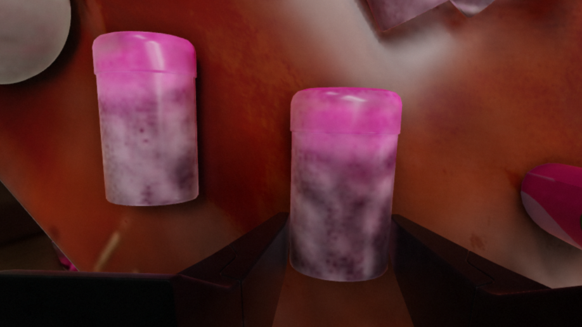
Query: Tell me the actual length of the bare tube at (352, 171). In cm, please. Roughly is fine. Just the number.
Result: 6
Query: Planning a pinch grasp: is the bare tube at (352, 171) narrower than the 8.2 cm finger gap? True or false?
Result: true
